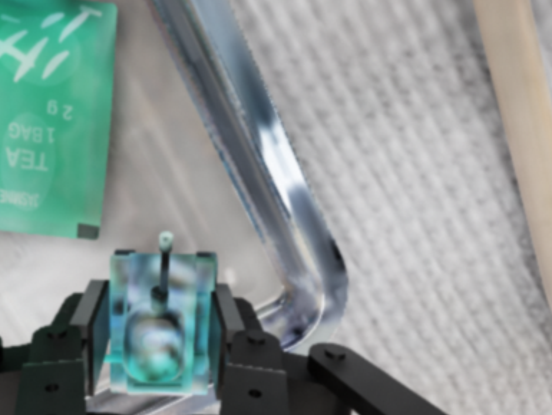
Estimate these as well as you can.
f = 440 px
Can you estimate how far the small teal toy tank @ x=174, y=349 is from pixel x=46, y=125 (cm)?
9.7cm.
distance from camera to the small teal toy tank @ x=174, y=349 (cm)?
13.1cm.
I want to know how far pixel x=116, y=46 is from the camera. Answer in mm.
163mm.
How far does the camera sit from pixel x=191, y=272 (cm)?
14.0cm.
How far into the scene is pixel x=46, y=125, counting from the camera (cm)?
15.5cm.
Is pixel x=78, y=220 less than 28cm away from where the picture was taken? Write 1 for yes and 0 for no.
1
